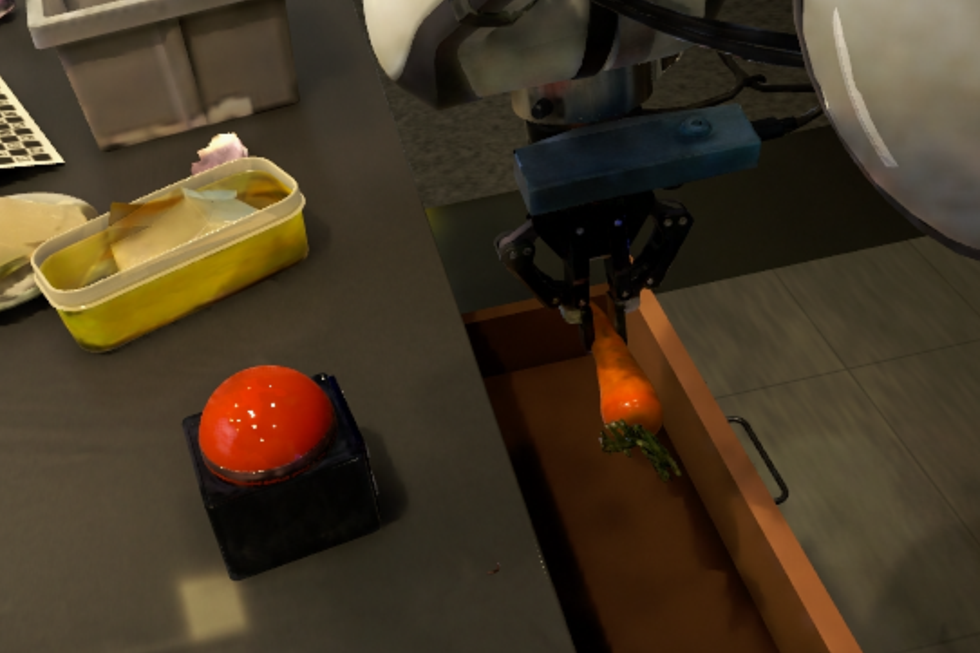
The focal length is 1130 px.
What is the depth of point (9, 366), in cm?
97.1
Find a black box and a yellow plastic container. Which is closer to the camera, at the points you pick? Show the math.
Black box: at (264, 511), depth ≈ 72.3 cm
Yellow plastic container: at (270, 248), depth ≈ 100.4 cm
Comparison: 72.3 < 100.4
Closer: black box
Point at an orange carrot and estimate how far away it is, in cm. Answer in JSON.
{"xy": [626, 407], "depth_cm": 71.6}
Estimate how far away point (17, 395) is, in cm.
93.8
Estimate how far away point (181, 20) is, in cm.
118.9
